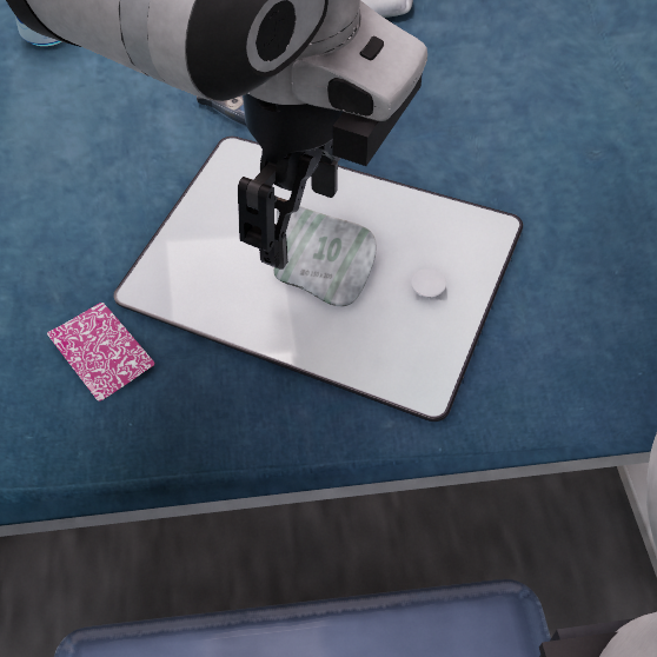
In camera coordinates, the spot at [154, 533] has a depth of 140.7 cm.
The pink card at [98, 344] sits 72.1 cm from the camera.
From the camera's viewpoint, the farther of the spot at [347, 642] and the spot at [230, 306] is the spot at [347, 642].
The spot at [272, 463] is at a depth of 65.7 cm.
Along the camera's viewing axis, the spot at [372, 500] is 144.2 cm out.
